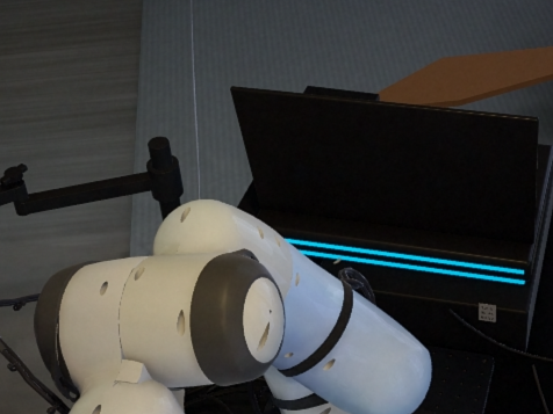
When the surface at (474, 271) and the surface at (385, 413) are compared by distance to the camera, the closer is the surface at (385, 413).
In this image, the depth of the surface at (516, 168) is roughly 1.6 m.
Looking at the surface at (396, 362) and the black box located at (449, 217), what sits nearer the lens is the surface at (396, 362).
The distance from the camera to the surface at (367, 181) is 1.7 m.
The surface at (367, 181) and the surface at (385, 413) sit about 0.6 m from each other.
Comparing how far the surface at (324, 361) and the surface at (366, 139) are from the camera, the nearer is the surface at (324, 361).
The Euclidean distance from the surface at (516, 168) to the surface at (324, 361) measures 0.5 m.
